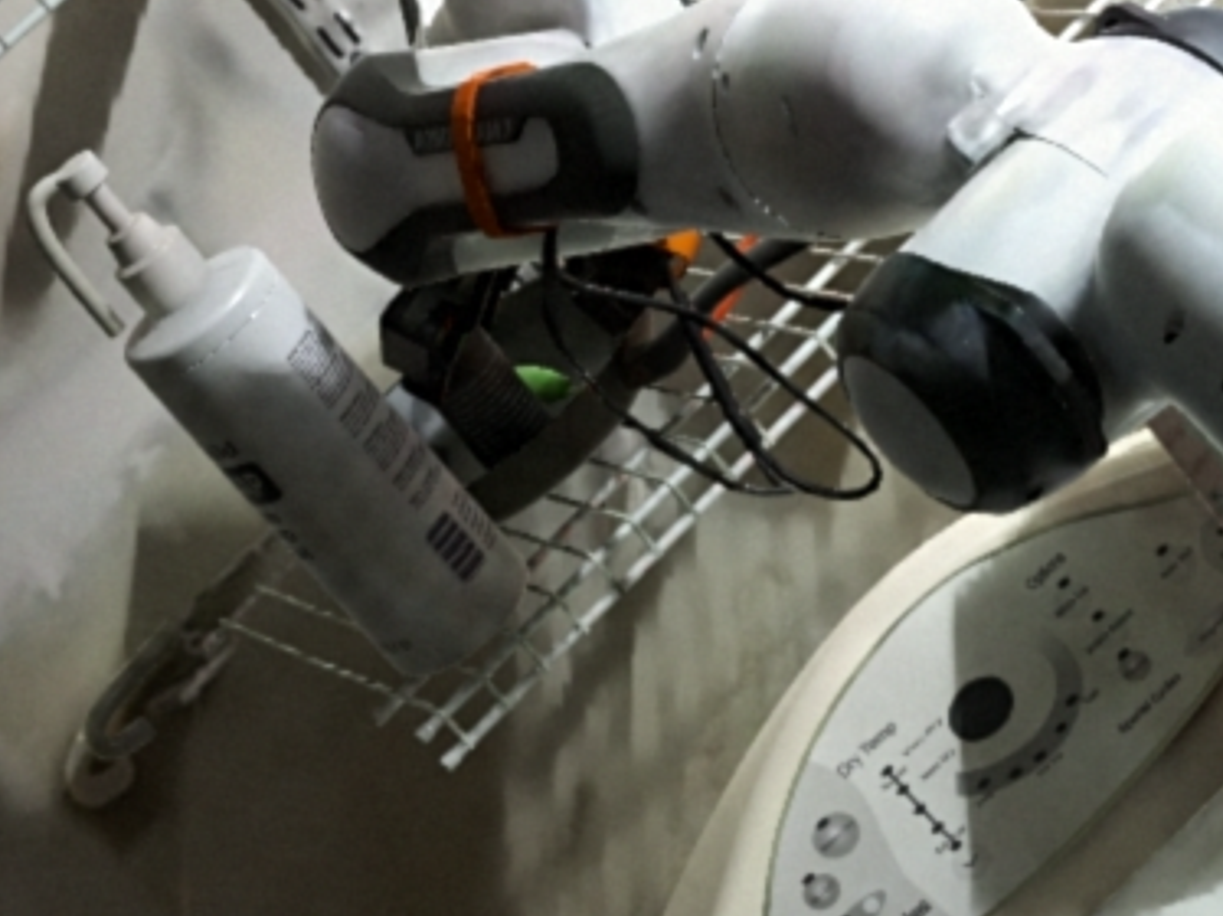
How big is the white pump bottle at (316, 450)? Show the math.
True size ≈ 21.1 cm
Edges: (190, 303), (482, 644)
Size in pixels = √((482 - 190)² + (644 - 303)²) = 449 px
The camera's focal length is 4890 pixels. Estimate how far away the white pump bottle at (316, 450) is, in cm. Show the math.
Distance = focal length × true size / size in pixels = 4890 × 21.1 / 449 = 229.8 cm
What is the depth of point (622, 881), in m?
2.66
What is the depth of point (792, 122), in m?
1.80
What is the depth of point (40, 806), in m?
2.50
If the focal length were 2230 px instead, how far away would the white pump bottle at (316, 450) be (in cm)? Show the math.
Distance = focal length × true size / size in pixels = 2230 × 21.1 / 449 = 104.8 cm
